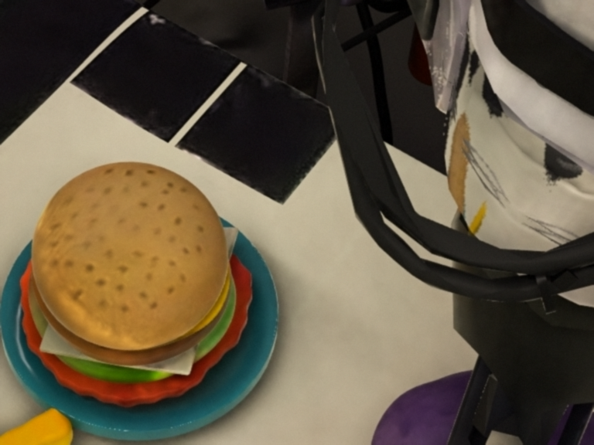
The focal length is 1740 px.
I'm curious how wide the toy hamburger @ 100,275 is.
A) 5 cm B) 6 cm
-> B
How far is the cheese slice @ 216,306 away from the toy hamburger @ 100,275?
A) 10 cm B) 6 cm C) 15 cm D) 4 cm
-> D
